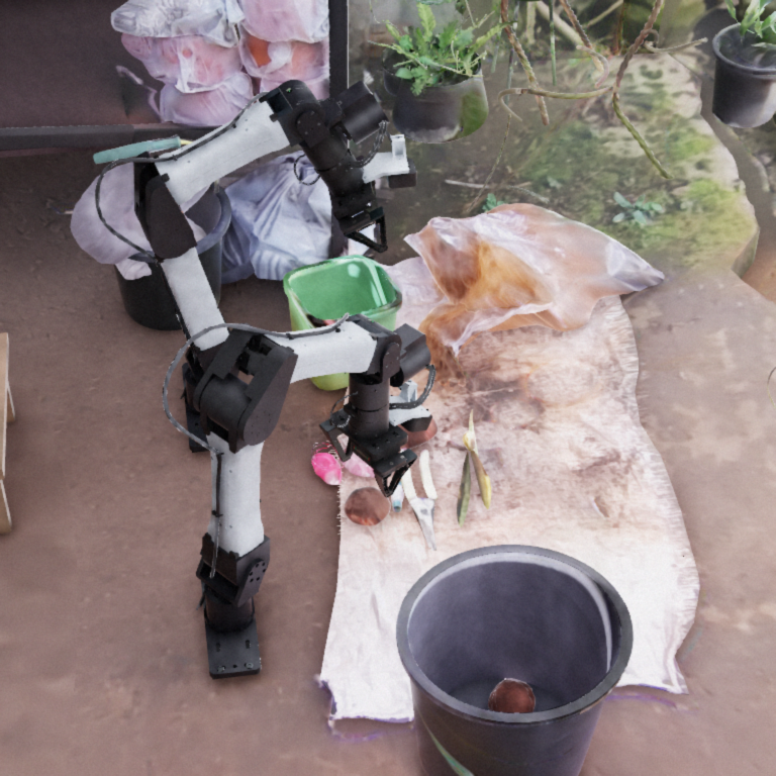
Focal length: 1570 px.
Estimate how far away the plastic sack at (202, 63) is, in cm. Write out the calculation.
True size ~ 16.0 cm
Edge pixels: (142, 62), (242, 64)
Size in pixels = sqrt((242 - 142)**2 + (64 - 62)**2) = 100 px
Distance from the camera = focal length * true size / size in pixels = 1570 * 16.0 / 100 = 251.2 cm
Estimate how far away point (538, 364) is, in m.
2.591
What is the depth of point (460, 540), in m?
2.303
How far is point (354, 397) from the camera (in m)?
2.160
